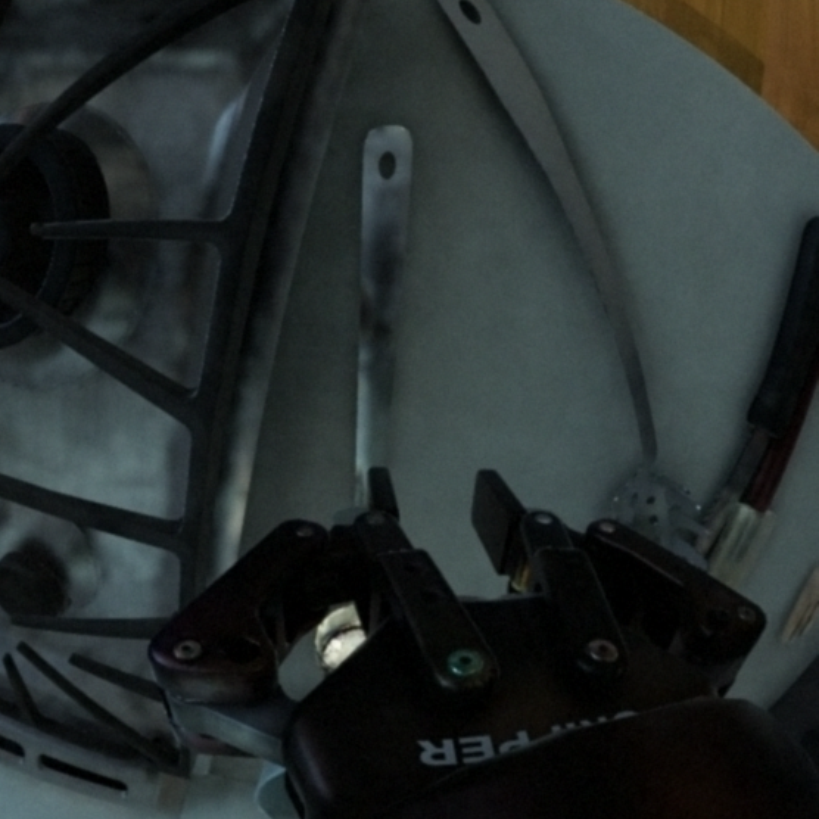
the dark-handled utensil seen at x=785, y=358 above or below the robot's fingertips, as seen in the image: above
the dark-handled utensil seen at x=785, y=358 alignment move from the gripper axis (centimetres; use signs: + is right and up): +21.5, +6.1
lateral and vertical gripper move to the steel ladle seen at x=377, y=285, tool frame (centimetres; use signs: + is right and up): -1.6, +7.3
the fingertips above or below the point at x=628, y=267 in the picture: below
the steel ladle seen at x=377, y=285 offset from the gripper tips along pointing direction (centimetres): 4.9
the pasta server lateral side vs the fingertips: right
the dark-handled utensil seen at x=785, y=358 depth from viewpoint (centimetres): 18.0
